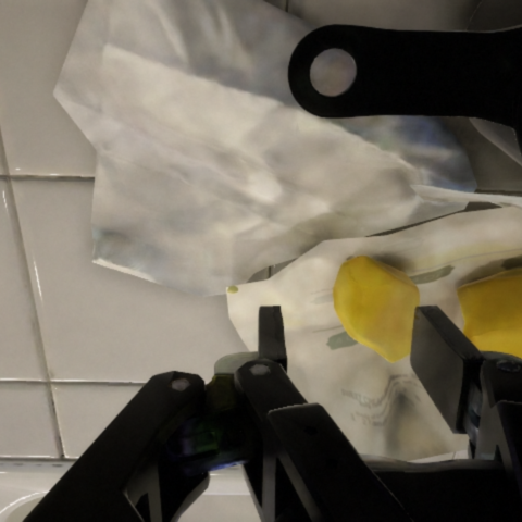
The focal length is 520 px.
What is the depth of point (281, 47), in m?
0.182
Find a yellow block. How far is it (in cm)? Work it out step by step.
Pixel: (370, 305)
Edge pixels: (360, 342), (394, 267)
Span in pixels = √((394 − 360)² + (342 − 267)²) = 82 px
Physical span ≈ 3.5 cm
Depth = focal length × physical span ÷ span in pixels = 520 × 3.5 ÷ 82 = 22.2 cm
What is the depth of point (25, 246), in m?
0.231
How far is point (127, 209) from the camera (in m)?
0.218
